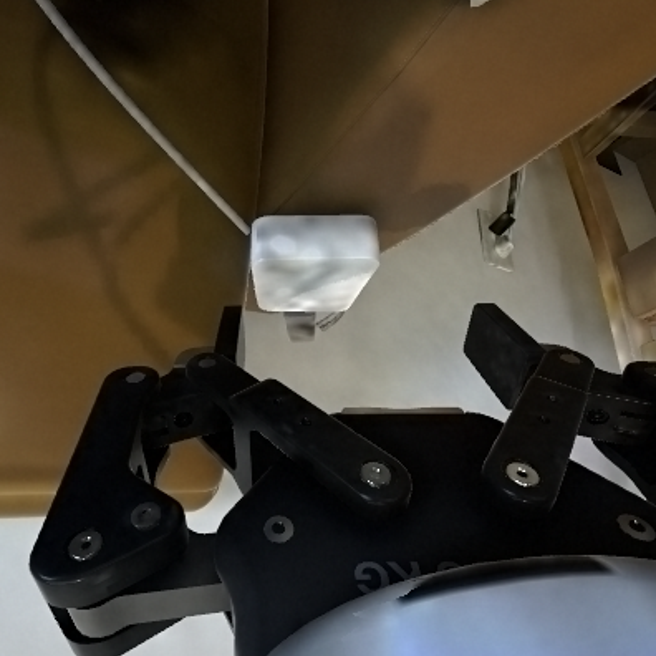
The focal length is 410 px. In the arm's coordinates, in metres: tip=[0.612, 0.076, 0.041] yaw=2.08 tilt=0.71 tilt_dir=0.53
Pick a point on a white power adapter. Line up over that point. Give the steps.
White power adapter: at (295, 264)
Where the gripper would land: (335, 147)
Gap right in the image ≈ -0.019 m
Gap up in the image ≈ -0.043 m
Image right, in the arm's axes = (cos(yaw), sin(yaw)) = (cos(2.08), sin(2.08)) = (-0.487, 0.873)
Image up, in the arm's axes = (-sin(yaw), cos(yaw)) = (-0.873, -0.487)
Move = gap right × image right + gap up × image up = -0.019 × (-0.487, 0.873) + (-0.043) × (-0.873, -0.487) = (0.047, 0.004) m
Target = tip + move = (0.612, 0.076) + (0.047, 0.004) = (0.659, 0.080) m
Length of the move = √(0.047² + 0.004²) = 0.047 m
Lined up to begin with (within 0.02 m)? 0.047 ≥ 0.02, so no
